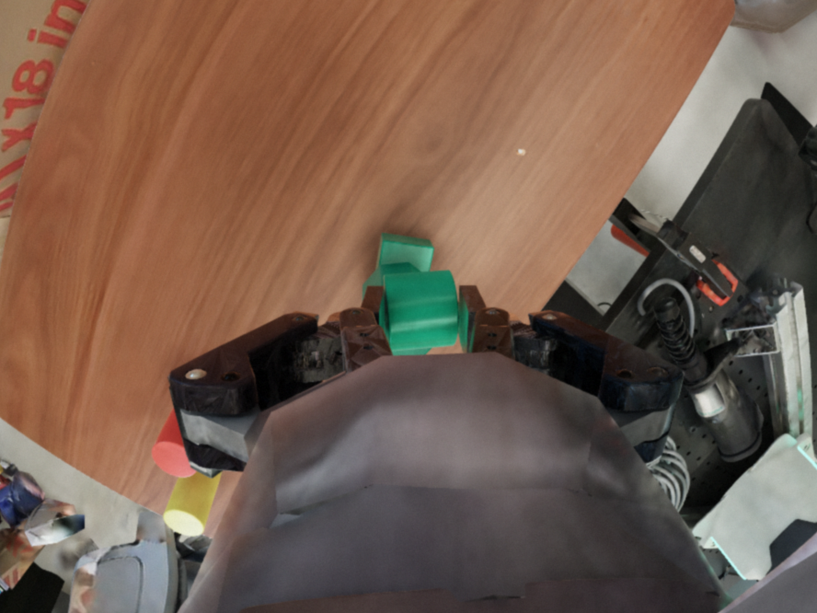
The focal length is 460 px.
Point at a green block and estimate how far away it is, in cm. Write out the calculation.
Pixel: (420, 248)
Edge pixels: (378, 250), (432, 258)
Size in pixels = √((432 − 378)² + (258 − 250)²) = 55 px
Real size ≈ 2.9 cm
Depth = focal length × real size / size in pixels = 460 × 2.9 / 55 = 24.3 cm
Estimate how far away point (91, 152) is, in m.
0.222
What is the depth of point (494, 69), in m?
0.231
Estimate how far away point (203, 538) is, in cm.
74.8
